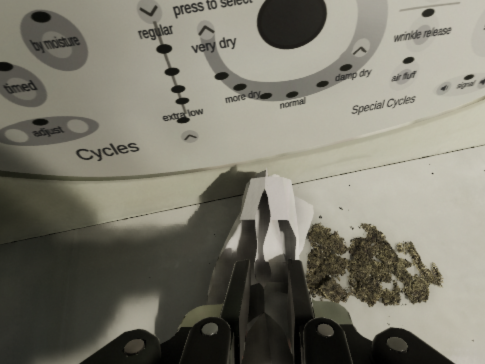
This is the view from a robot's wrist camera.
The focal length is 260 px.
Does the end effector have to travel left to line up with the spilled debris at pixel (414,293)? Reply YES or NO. NO
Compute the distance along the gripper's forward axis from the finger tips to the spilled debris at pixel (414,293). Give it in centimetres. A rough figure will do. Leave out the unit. 3
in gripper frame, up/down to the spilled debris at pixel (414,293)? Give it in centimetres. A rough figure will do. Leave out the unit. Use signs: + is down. 3
